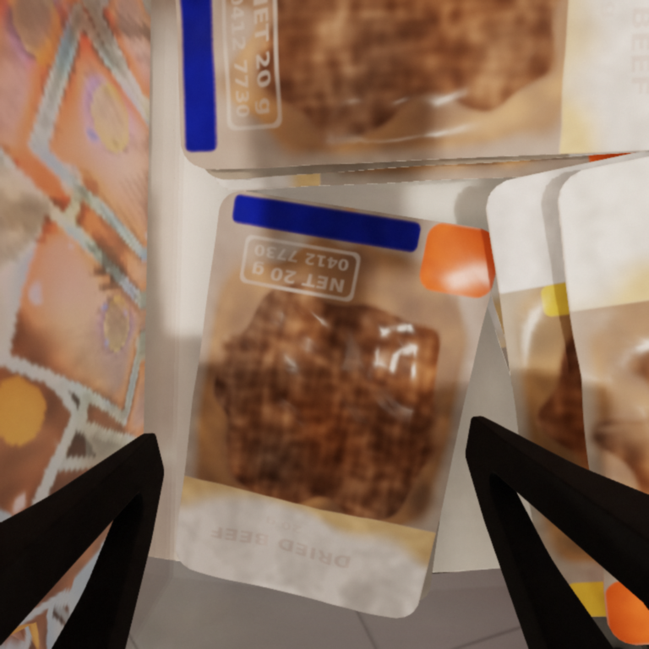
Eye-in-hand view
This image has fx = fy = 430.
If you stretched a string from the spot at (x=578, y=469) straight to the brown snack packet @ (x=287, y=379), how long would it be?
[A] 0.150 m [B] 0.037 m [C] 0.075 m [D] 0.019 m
C
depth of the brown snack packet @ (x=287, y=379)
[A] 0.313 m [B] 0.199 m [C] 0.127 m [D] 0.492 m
C
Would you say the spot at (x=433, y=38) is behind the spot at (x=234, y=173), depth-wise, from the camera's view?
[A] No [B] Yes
A
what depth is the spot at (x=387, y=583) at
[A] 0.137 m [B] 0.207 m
A
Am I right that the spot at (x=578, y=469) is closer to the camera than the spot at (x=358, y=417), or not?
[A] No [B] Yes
B
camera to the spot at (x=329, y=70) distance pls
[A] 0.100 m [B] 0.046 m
A
